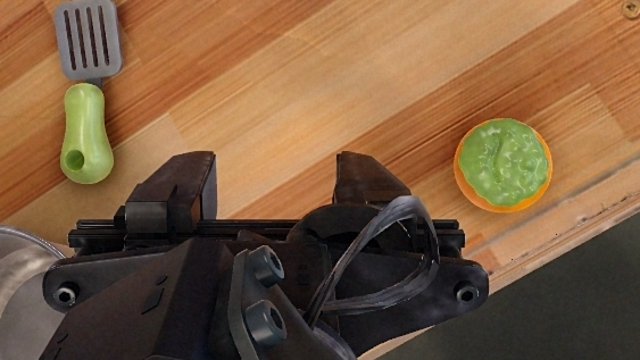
Which is farther away in this picture, point 52,358 or the toy seen at 509,173?
The toy seen at 509,173.
Taking depth into account, what's the distance between point 351,310 and the spatula seen at 88,125? I need it in centimetres.
22.5 cm.
How far would I have to move to get from point 591,257 to the toy seen at 509,173 in a straight line? I need it in centimetres.
58.3 cm.
